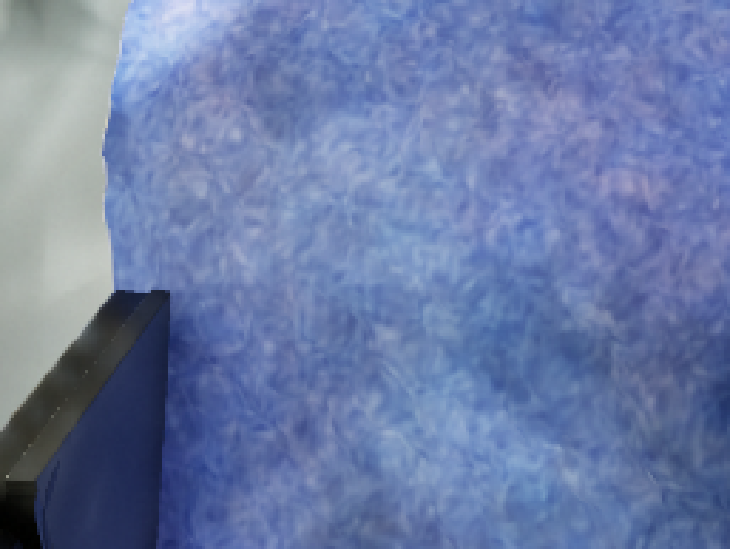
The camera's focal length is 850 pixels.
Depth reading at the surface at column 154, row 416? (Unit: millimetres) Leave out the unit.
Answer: 81
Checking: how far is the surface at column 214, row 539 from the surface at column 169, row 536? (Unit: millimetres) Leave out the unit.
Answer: 4
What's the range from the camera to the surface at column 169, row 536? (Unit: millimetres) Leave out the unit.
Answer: 83
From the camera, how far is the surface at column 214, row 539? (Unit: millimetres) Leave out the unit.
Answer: 81
